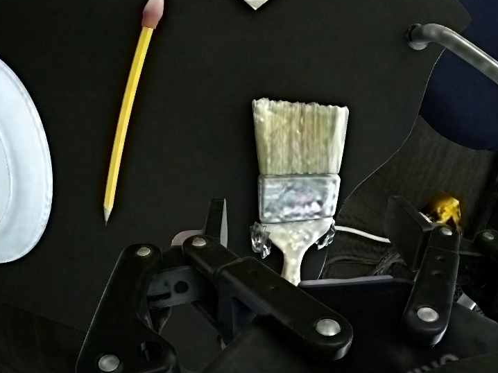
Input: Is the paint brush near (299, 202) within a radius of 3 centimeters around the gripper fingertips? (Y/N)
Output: N
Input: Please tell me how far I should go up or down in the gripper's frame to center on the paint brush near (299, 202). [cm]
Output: down: 2.1 centimeters
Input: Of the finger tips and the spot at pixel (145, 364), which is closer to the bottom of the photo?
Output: the spot at pixel (145, 364)
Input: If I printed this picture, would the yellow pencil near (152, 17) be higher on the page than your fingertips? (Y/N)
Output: Y
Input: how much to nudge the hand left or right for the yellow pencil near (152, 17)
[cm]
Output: left: 8.5 centimeters
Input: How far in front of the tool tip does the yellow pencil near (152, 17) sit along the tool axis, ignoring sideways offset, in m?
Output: 0.054 meters
